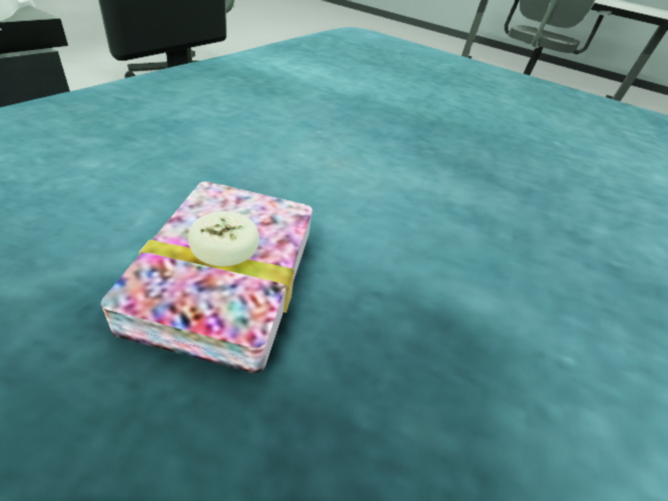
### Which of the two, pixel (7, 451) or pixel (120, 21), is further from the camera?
The farther one is pixel (120, 21).

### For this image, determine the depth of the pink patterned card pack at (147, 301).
About 12.4 centimetres.

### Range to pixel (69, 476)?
Roughly 9.8 centimetres.

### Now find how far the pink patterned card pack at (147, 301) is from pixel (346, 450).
approx 8.0 centimetres

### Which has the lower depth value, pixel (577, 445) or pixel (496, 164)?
The nearer one is pixel (577, 445).

